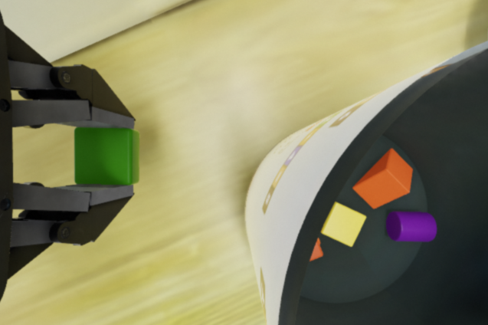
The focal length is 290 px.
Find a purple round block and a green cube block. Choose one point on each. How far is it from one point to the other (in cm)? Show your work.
Purple round block: at (417, 224), depth ≈ 26.2 cm
Green cube block: at (103, 152), depth ≈ 15.3 cm
Gap in the image plane ≈ 24.2 cm
Depth gap = 26.2 - 15.3 = 10.9 cm
Distance = √(gap in the image plane² + depth gap²) = √(24.2² + 10.9²) = 26.5 cm
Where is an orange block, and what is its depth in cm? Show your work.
Pixel: (381, 177)
Edge pixels: (367, 203), (407, 163)
Apparent size = √((407 - 367)² + (203 - 163)²) = 57 px
Real size ≈ 5.5 cm
Depth = focal length · real size / apparent size = 290 · 5.5 / 57 = 28.0 cm
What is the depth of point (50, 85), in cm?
10.6
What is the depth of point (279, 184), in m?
0.139
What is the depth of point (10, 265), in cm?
9.3
